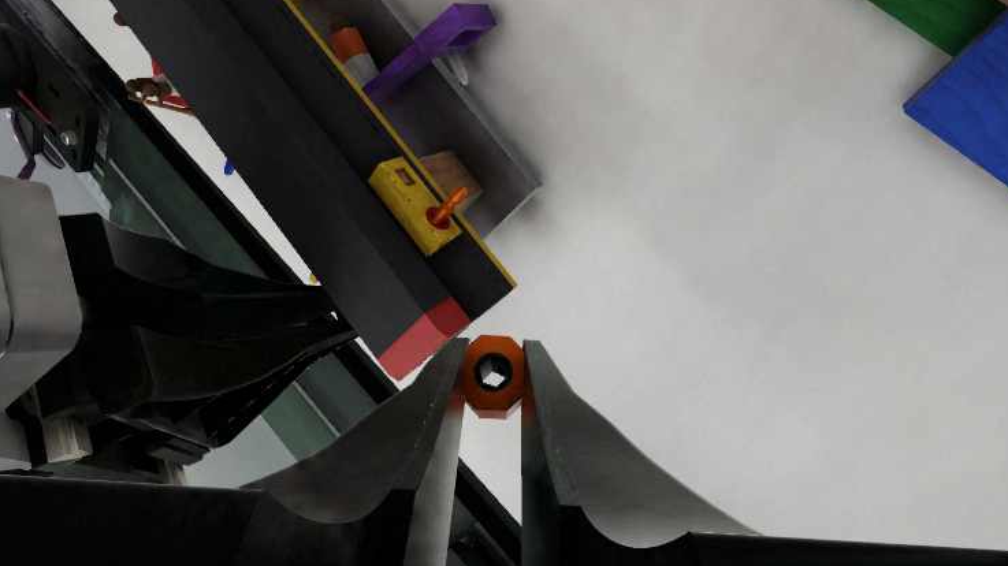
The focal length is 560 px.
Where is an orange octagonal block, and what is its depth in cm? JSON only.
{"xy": [505, 352], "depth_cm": 13.1}
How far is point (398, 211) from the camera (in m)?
0.218
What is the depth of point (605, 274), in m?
0.258
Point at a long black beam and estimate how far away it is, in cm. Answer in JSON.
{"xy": [279, 153], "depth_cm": 21.4}
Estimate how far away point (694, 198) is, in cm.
22.6
